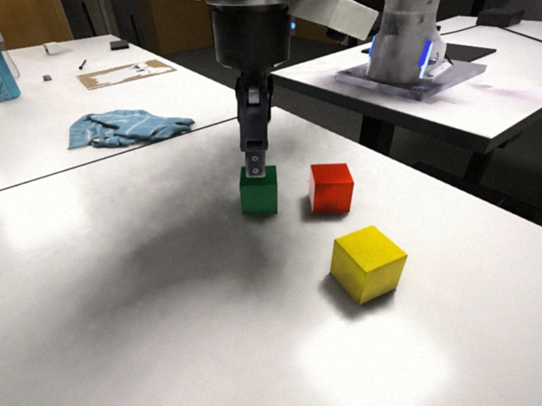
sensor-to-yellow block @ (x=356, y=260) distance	12.0 in.
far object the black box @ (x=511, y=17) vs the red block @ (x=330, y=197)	The black box.
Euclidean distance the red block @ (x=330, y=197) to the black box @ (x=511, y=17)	54.4 in.
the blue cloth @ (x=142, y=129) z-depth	24.8 in.
